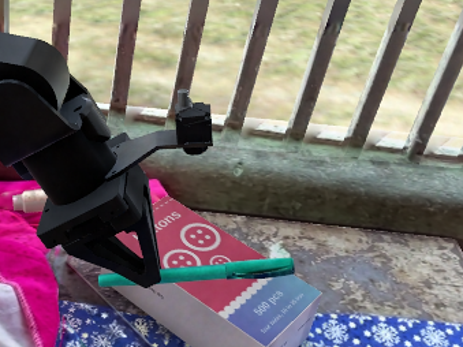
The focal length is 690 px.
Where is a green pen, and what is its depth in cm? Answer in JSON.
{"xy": [189, 272], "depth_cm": 53.5}
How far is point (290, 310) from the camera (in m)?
0.586
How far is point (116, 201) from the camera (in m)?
0.455
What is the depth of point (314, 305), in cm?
60.6
